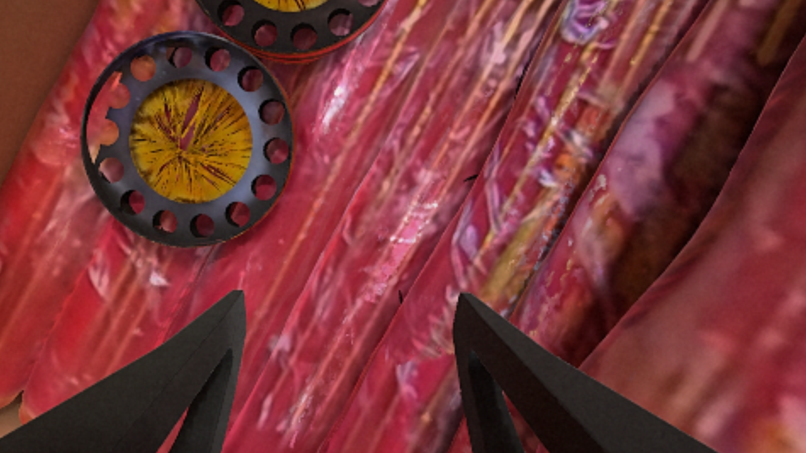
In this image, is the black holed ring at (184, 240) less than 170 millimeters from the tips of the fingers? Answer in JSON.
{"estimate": false}

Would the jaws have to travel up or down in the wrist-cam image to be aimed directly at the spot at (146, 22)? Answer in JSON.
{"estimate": "up"}

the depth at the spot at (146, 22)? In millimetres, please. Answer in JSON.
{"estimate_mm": 335}

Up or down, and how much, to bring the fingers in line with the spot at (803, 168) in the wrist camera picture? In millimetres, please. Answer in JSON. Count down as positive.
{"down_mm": -24}

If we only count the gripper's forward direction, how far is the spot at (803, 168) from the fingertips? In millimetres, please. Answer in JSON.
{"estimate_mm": 41}

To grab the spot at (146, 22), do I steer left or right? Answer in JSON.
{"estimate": "left"}

